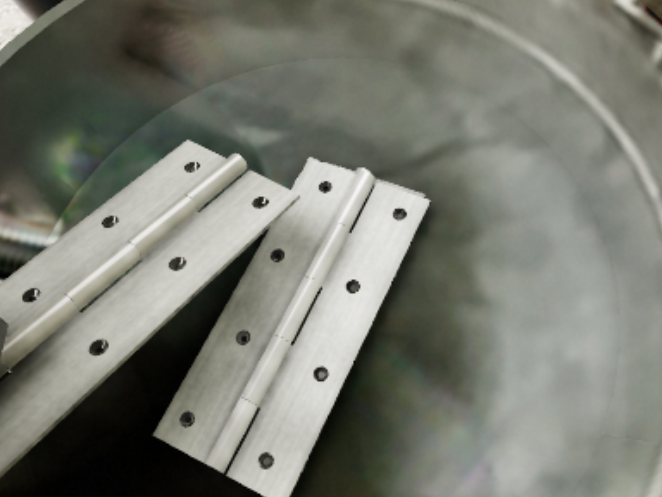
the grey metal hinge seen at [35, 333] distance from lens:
208mm
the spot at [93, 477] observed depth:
268mm
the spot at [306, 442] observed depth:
257mm
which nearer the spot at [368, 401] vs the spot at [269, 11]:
the spot at [368, 401]
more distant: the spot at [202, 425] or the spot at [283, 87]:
the spot at [283, 87]
